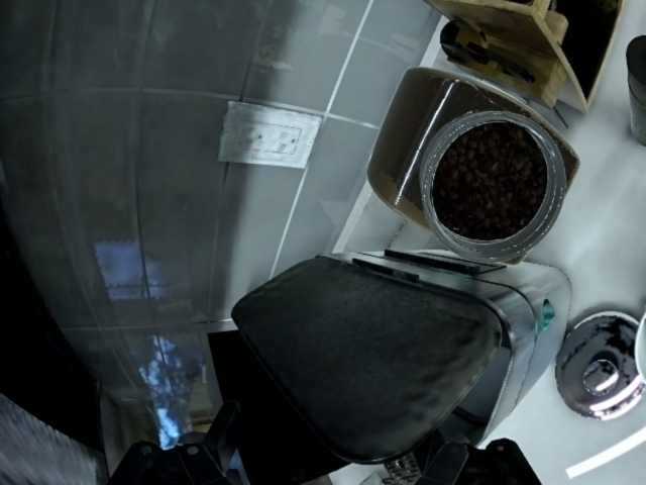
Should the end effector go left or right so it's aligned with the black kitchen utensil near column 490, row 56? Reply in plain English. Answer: The black kitchen utensil near column 490, row 56 lies to the gripper's right.
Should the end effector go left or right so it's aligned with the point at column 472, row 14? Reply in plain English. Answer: The point at column 472, row 14 lies to the gripper's right.
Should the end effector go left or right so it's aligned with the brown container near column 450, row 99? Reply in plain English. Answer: The brown container near column 450, row 99 lies to the gripper's right.
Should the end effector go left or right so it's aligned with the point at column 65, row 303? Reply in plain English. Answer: The point at column 65, row 303 lies to the gripper's left.
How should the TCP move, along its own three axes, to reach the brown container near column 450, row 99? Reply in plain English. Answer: The TCP reaches the brown container near column 450, row 99 after a tool-frame translation of 98 mm right, 197 mm up and 57 mm forward.
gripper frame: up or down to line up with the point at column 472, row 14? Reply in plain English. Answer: In the tool frame, the vertical direction toward the point at column 472, row 14 is up.
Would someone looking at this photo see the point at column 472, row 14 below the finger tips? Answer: No.
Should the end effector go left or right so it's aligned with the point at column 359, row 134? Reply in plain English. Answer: The point at column 359, row 134 lies to the gripper's right.
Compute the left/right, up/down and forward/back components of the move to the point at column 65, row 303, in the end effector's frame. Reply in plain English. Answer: In the end effector's own frame, reaching the point at column 65, row 303 takes a move of 411 mm left, 17 mm down and 175 mm forward.
